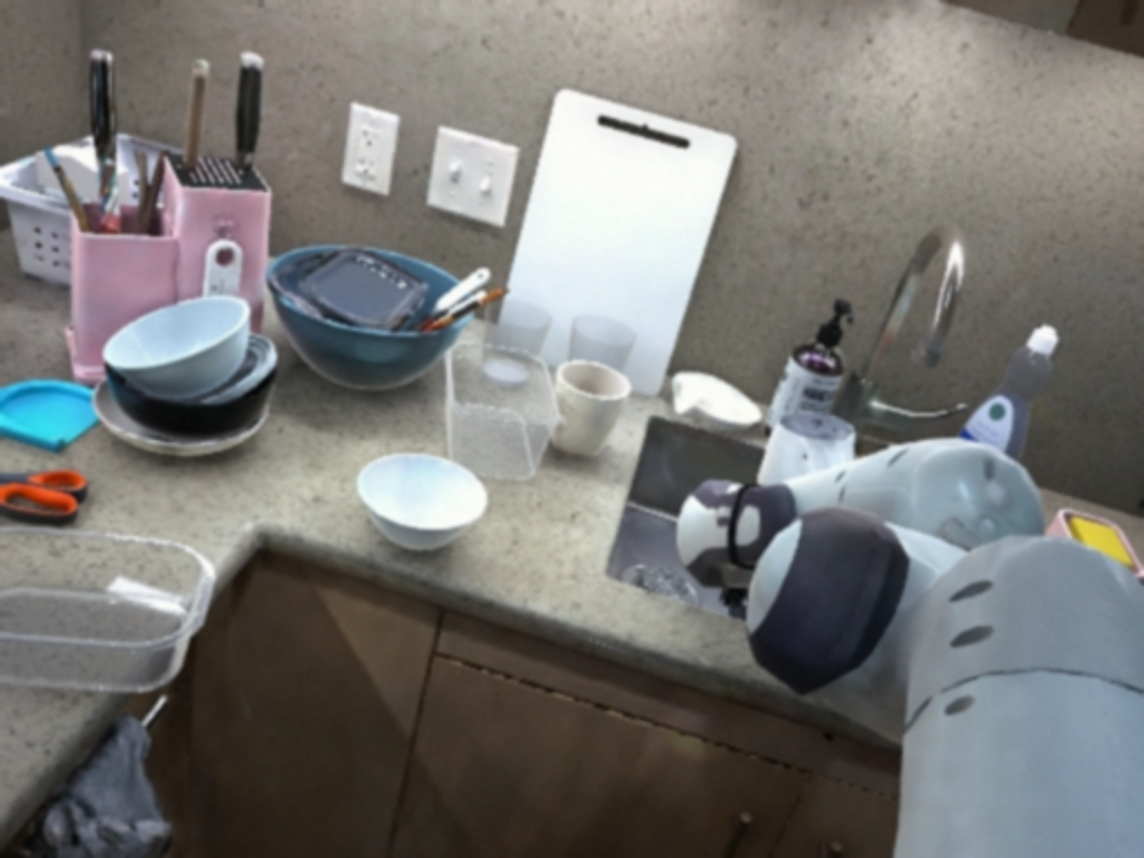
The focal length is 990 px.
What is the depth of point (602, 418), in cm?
118.0
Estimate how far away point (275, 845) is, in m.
1.223
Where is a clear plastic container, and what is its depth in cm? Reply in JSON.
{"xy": [99, 595], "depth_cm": 83.2}
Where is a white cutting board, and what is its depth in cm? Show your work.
Pixel: (593, 222)
Opposite edges: (525, 217), (699, 269)
Size in pixels = sqrt((699 - 525)**2 + (269 - 217)**2) = 182 px
Actual size ~ 25.1 cm
Depth = focal length * actual size / size in pixels = 990 * 25.1 / 182 = 136.5 cm
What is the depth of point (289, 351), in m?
1.280
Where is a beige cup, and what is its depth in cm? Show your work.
Pixel: (595, 416)
Opposite edges: (588, 457), (593, 362)
Size in pixels = sqrt((593 - 588)**2 + (457 - 362)**2) = 95 px
Actual size ~ 12.2 cm
Depth = focal length * actual size / size in pixels = 990 * 12.2 / 95 = 127.1 cm
